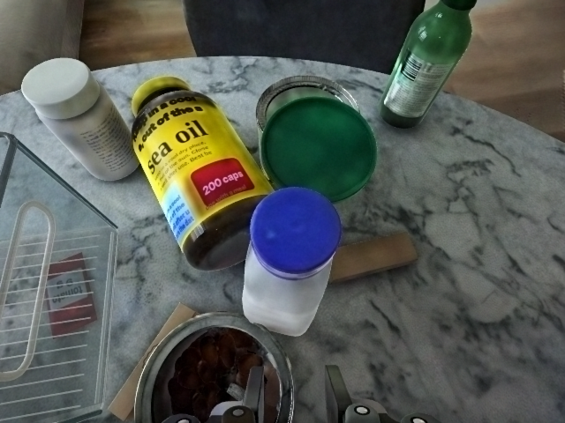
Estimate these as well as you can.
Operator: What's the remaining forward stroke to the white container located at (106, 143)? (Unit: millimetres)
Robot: approx. 89 mm
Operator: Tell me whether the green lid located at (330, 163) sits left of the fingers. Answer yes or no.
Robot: no
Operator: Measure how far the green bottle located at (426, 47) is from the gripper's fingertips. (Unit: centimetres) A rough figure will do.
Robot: approx. 26 cm
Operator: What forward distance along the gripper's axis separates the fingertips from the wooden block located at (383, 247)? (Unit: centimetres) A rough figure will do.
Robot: approx. 10 cm
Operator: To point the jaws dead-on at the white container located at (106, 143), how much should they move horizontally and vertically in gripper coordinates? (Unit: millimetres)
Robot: left by 149 mm and up by 148 mm
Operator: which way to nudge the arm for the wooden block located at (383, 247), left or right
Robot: right
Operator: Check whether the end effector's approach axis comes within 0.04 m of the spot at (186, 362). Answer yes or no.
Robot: no
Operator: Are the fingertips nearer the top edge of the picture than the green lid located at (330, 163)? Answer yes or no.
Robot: no
